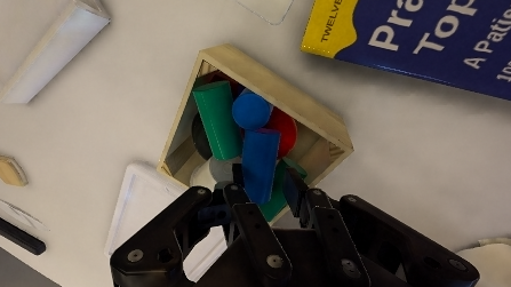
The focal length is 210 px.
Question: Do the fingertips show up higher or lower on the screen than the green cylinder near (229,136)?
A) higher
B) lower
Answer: B

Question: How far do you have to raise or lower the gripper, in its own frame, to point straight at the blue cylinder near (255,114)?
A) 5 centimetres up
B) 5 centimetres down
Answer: A

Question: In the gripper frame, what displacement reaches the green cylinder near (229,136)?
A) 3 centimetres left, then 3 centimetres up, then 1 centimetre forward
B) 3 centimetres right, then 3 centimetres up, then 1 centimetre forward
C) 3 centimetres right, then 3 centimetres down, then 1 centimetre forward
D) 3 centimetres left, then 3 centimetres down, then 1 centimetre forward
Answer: A

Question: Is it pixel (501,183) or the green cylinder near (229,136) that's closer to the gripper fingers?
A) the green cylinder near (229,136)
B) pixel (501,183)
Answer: A

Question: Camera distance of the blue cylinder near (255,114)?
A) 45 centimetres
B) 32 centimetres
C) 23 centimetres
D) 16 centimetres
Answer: D

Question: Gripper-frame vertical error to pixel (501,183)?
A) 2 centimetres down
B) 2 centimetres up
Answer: A

